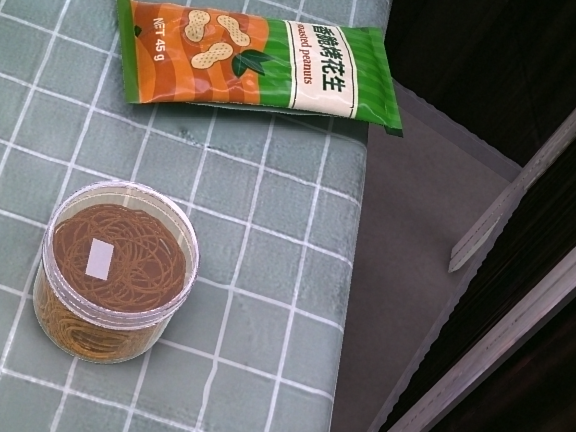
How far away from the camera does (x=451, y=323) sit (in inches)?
51.94

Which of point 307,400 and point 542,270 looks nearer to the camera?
point 307,400

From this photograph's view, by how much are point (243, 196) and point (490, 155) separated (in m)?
0.841

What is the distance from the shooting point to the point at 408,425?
105.7 cm

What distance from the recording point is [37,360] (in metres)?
0.661

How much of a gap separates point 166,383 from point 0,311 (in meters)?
0.104

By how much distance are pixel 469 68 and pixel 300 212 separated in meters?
0.750

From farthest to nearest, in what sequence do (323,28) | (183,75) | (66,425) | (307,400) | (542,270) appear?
(542,270)
(323,28)
(183,75)
(307,400)
(66,425)

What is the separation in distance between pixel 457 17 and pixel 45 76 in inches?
30.03

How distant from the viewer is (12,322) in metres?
0.666

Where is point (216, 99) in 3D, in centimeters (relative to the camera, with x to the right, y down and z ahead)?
(-4.6, -7.5, 75.4)

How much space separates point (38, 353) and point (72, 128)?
0.156 m

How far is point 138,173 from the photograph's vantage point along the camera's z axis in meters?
0.742

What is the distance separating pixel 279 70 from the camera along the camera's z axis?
770 mm

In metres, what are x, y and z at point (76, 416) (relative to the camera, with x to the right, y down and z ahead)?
(-0.118, 0.112, 0.652)

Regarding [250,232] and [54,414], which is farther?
[250,232]

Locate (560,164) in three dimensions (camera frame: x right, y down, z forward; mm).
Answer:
(313, -59, 1356)

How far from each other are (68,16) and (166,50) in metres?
0.080

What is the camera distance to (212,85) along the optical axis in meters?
0.751

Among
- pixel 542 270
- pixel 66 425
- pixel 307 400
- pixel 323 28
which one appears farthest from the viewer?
pixel 542 270

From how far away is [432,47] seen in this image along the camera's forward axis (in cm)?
146.5

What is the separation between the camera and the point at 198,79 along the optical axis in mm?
750
